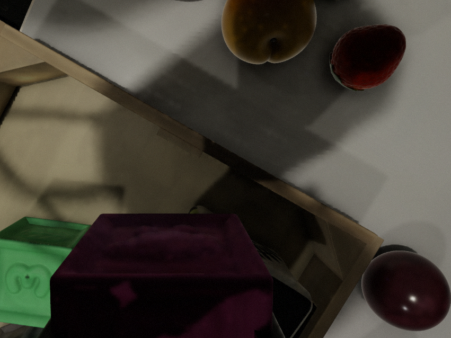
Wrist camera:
Operator: Check the distance from my fingertips to the red strawberry. (in cm) Tell me briefly.
Robot: The gap from the gripper tips to the red strawberry is around 20.5 cm.
Operator: gap between jaw tips and the dark purple plum (cm)? Tell me briefly.
Robot: The gap between the jaw tips and the dark purple plum is about 20.8 cm.
